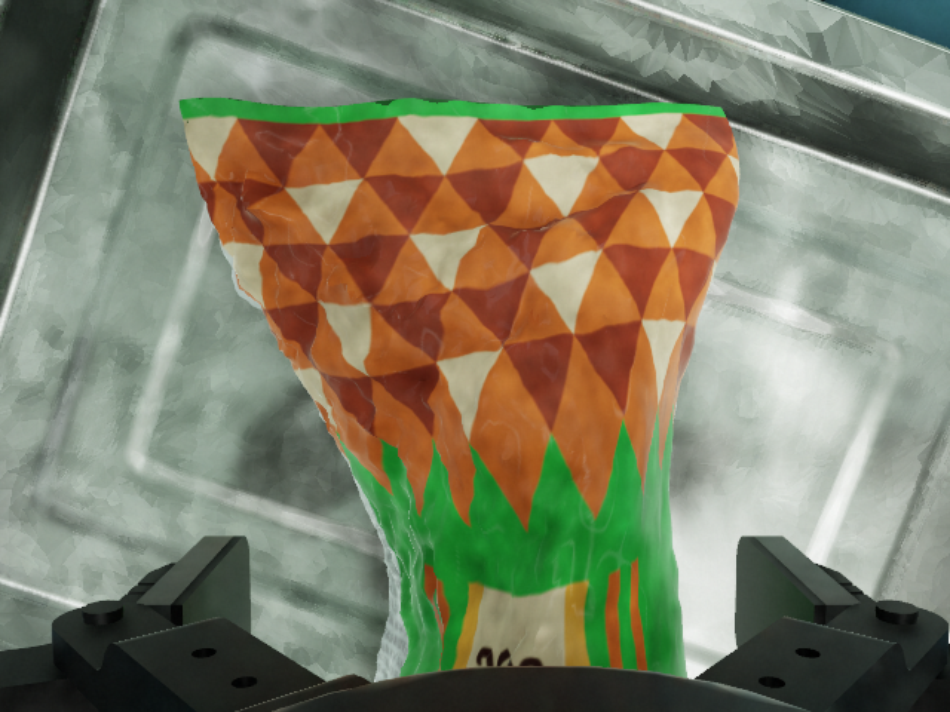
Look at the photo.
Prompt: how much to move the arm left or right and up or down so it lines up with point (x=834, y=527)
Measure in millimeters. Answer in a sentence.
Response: Relative to where the gripper currently aims, point (x=834, y=527) lies 73 mm right and 2 mm up.

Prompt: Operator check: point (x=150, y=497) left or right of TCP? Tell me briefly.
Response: To center on point (x=150, y=497), the arm must translate left.

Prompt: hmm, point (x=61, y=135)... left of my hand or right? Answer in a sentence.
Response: To line up with point (x=61, y=135), the gripper must shift left.

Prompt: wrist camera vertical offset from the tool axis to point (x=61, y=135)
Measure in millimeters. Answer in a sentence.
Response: To bring the jaws onto point (x=61, y=135) vertically in the wrist view, the gripper should travel 83 mm up.

